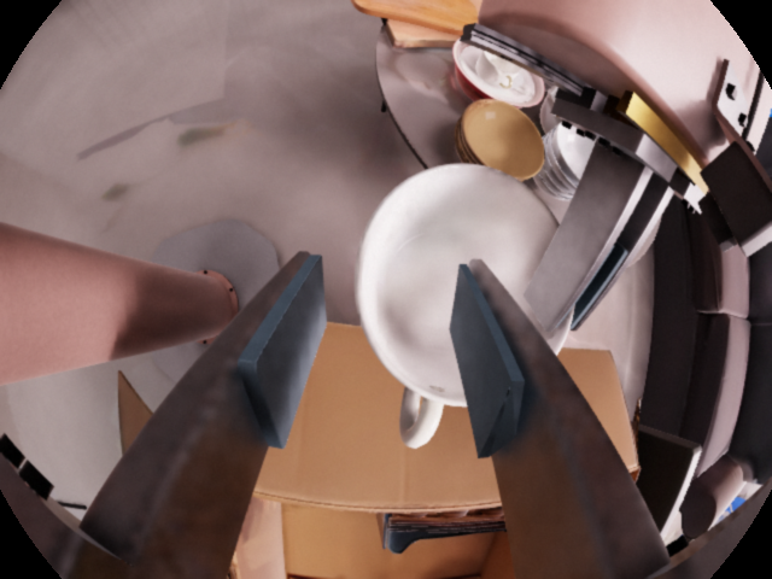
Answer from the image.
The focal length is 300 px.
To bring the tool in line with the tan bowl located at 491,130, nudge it right.
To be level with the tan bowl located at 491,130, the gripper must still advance 385 millimeters.
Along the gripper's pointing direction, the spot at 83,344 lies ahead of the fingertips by 86 millimeters.
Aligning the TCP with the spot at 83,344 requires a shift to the left.
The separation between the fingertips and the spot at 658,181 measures 104 millimeters.
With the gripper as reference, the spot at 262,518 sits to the left.
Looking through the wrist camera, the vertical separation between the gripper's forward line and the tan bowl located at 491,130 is 74 millimeters up.
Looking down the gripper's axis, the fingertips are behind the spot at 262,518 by 31 millimeters.
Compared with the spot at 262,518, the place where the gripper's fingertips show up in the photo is higher.
